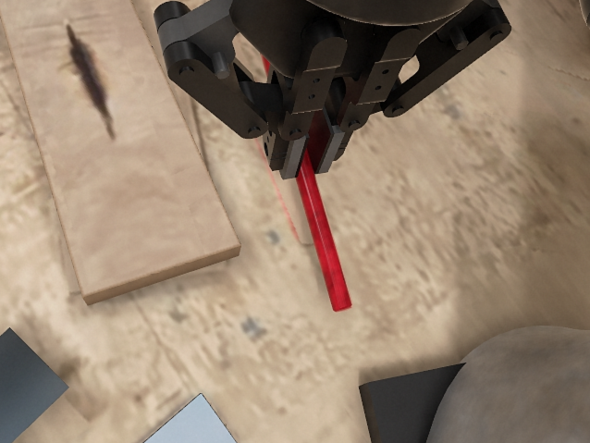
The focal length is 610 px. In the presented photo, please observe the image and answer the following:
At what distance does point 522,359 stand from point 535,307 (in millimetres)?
77

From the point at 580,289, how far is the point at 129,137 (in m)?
0.252

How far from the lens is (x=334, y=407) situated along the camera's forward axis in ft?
0.953

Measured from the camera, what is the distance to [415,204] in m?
0.336

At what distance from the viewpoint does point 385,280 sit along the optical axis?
317mm

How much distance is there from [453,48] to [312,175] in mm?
87

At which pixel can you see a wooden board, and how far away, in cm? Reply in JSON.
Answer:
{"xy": [91, 88], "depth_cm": 31.0}

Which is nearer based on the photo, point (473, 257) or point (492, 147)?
point (473, 257)

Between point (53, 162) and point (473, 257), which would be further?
point (473, 257)

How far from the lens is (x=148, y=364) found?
0.930 ft

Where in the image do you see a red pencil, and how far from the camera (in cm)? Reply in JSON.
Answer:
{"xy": [339, 289], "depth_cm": 26.9}

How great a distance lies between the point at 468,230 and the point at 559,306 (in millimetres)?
63

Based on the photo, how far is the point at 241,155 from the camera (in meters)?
0.329

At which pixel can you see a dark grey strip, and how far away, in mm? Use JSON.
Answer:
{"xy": [9, 375], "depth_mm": 246}

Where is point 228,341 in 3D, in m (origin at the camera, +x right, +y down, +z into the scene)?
(-0.032, 0.058, 0.293)

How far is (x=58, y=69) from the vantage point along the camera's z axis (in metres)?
0.310

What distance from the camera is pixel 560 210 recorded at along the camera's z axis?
350mm

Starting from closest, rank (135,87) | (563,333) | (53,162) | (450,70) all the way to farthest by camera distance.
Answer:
(450,70) < (563,333) < (53,162) < (135,87)

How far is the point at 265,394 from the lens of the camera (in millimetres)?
287

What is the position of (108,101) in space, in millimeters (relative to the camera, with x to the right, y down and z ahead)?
(-93, -60, 309)
